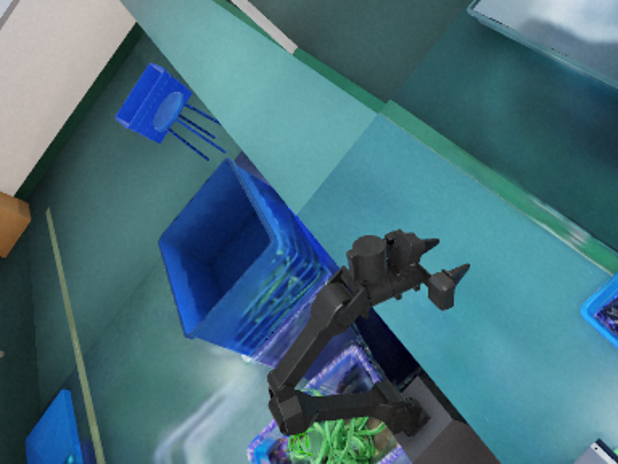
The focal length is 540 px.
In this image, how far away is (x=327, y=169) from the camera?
6.118ft

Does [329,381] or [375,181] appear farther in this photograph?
[329,381]

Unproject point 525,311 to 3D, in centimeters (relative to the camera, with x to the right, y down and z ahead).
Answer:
(48.0, 17.7, 118.6)

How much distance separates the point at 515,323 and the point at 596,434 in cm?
27.3

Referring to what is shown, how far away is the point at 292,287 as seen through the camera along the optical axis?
192.1 cm

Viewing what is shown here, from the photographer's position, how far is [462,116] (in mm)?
1550

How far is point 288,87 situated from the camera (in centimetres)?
225.8

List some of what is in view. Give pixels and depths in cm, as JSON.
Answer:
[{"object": "blue crate", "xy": [251, 242], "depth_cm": 232.0}]

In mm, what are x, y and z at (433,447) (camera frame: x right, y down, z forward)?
(285, 491, 1231)

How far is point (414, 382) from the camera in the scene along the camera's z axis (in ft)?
4.287

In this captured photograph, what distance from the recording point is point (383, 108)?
1.796m

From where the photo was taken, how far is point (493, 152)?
142.6 centimetres

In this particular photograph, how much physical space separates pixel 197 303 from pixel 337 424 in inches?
29.45

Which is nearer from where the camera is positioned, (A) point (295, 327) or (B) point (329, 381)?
(B) point (329, 381)

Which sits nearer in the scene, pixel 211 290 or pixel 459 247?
pixel 459 247

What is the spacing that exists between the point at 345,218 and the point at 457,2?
80.5 cm

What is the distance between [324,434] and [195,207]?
1.065 m

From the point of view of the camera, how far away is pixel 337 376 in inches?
70.84
